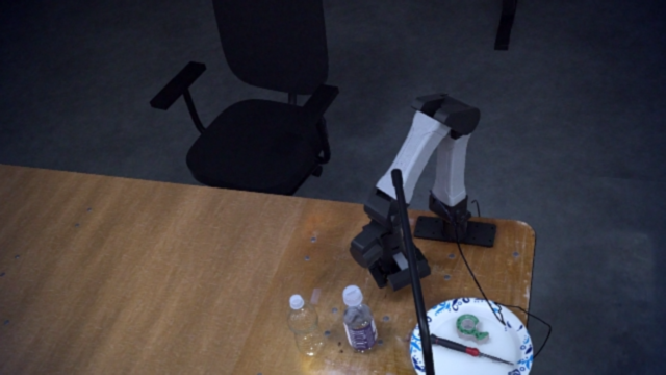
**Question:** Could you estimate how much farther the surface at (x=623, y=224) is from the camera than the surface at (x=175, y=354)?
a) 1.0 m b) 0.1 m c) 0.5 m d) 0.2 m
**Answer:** a

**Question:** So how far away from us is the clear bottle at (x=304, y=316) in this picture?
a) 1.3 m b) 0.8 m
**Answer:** a

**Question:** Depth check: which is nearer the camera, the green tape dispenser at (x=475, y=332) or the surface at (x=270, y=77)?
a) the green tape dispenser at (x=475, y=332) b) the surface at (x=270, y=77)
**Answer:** a

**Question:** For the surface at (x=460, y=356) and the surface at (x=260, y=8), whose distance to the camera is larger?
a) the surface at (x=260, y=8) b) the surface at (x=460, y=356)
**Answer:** a

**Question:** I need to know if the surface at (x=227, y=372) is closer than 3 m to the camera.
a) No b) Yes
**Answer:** b

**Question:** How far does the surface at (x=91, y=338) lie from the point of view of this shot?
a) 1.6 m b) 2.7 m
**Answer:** a

